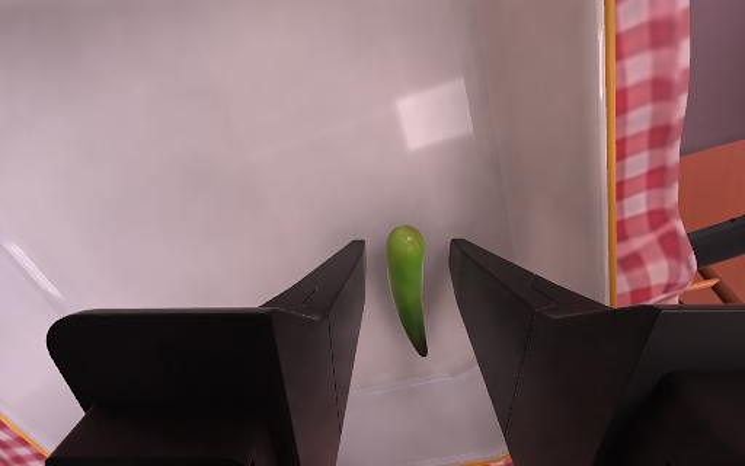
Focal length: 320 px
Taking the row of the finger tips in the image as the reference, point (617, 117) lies above it.
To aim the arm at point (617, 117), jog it 6.3 centimeters to the right and 4.4 centimeters up.
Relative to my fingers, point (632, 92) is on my right.
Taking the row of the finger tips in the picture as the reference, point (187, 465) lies below it.
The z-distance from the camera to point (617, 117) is 9.9 centimeters.
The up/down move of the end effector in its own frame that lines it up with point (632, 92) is 5.1 centimeters up.
